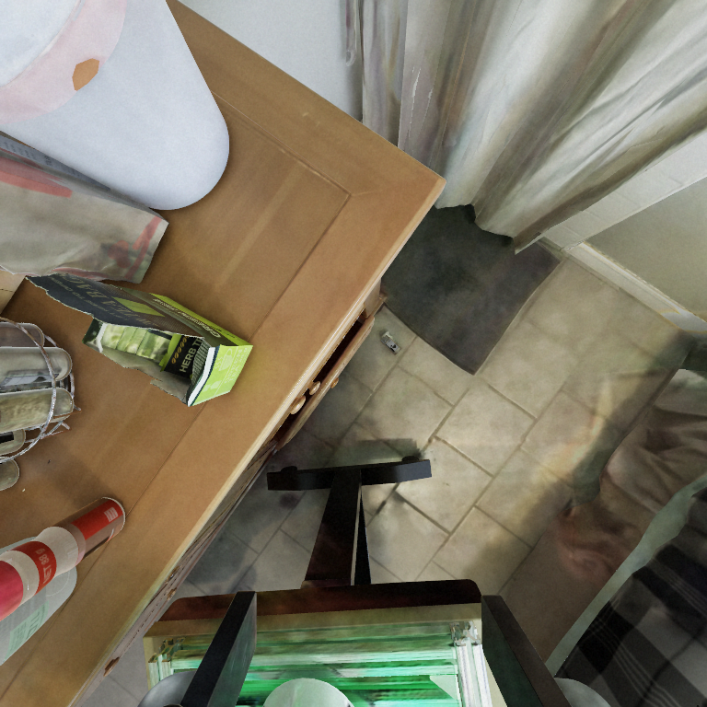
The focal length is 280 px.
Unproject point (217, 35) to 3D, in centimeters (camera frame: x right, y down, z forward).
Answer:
(-17.5, -41.1, 36.3)

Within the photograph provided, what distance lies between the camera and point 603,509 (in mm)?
1082

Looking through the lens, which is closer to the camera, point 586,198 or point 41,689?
point 41,689

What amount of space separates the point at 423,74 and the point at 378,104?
25.8 cm

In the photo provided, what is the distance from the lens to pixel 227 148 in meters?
0.354

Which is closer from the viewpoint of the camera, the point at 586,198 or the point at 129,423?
the point at 129,423

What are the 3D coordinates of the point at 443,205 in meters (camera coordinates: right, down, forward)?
(0.350, -0.577, 1.097)

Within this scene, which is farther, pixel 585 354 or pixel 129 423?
pixel 585 354

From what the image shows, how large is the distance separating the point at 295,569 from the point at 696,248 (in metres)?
1.879

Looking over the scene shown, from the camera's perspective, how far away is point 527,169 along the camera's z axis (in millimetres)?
765

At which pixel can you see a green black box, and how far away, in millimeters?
(151, 322), 228 millimeters

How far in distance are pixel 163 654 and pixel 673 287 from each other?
1.739m

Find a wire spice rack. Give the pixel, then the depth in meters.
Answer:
(64, 383), 0.373 meters

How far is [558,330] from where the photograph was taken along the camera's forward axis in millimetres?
1184

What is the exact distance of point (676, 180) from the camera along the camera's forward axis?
0.726m

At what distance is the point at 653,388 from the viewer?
1160mm

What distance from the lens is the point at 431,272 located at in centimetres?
121.2

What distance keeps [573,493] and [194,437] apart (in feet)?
4.850

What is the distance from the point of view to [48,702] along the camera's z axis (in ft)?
1.253

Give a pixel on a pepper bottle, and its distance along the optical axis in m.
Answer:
(55, 559), 0.289 m
